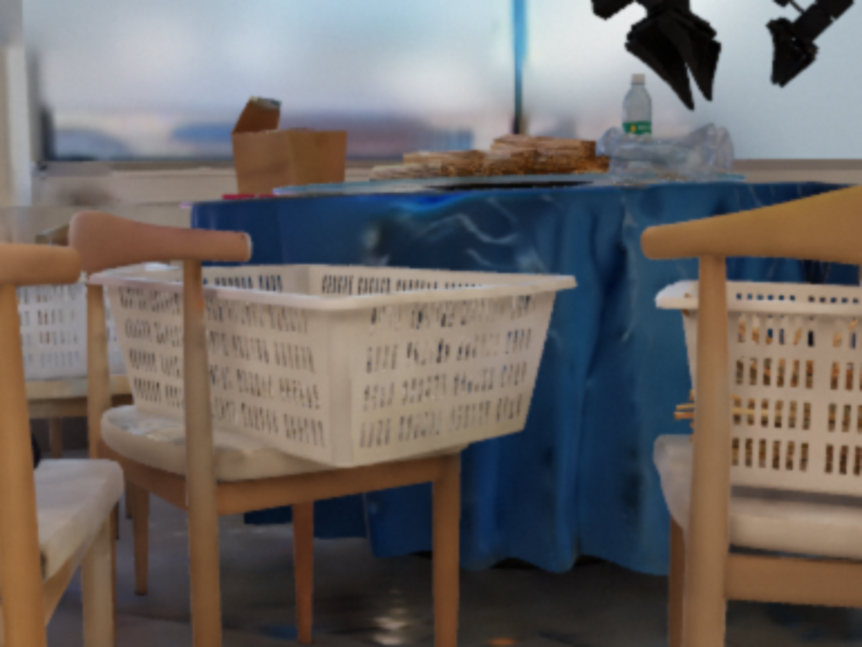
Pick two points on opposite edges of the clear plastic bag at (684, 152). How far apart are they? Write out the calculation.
Physical size ≈ 22.0 cm
Opposite edges: (595, 156), (734, 150)
Apparent size = √((734 - 595)² + (156 - 150)²) = 139 px
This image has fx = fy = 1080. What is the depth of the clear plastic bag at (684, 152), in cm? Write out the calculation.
Distance = focal length × physical size / apparent size = 1080 × 22.0 / 139 = 170.9 cm
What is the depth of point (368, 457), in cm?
124.5
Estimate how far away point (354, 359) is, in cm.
119.3
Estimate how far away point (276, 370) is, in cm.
127.3
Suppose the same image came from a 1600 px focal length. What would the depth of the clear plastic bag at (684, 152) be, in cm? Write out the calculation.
Distance = focal length × physical size / apparent size = 1600 × 22.0 / 139 = 253.2 cm
